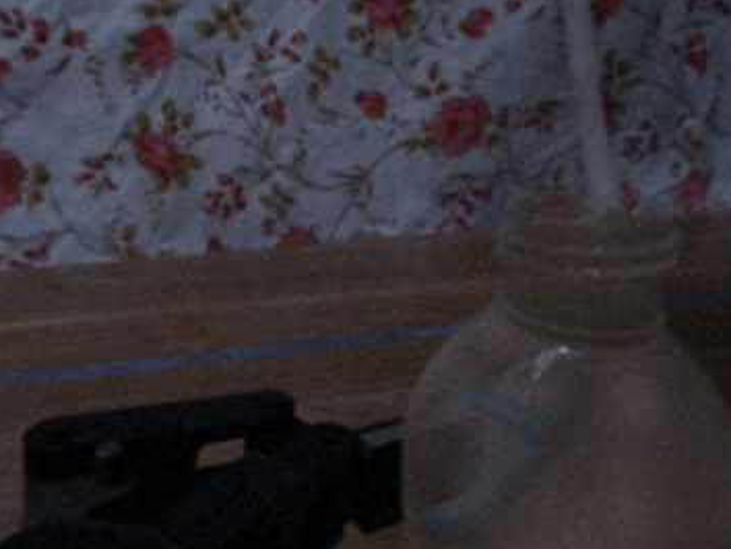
<question>Distance of point (87,273) relative to point (302,389)?
A. 22 cm
B. 37 cm</question>
<answer>B</answer>
<question>Would you say the clear dispenser bottle near (556,502) sits under 6 cm away from the camera?
A. Yes
B. No</question>
<answer>B</answer>
<question>Is point (170,21) located more distant from the camera compared to the black spray cap near (583,56)?
A. Yes
B. No</question>
<answer>A</answer>
